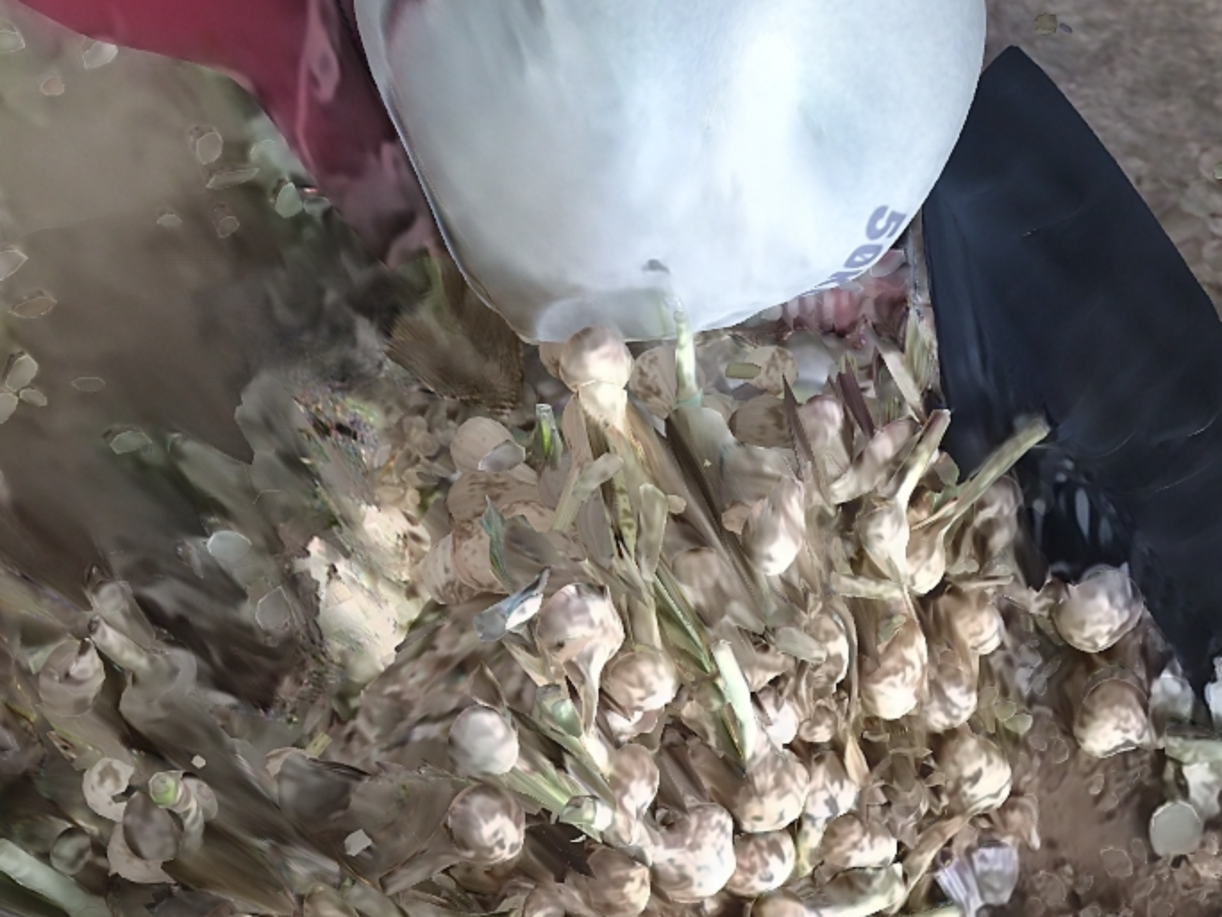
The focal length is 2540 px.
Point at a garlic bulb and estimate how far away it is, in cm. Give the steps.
Location: (697, 860)
Opposite edges: (677, 811), (707, 898)
Size in the image = sqrt((707 - 677)^2 + (898 - 811)^2) = 92 px
Actual size: about 5.3 cm
Distance from the camera = focal length * actual size / size in the image = 2540 * 5.3 / 92 = 146.3 cm
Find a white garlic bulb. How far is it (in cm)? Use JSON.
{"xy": [799, 914], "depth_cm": 148.0}
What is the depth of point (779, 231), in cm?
158.7
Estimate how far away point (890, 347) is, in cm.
166.4
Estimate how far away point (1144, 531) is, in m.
1.585
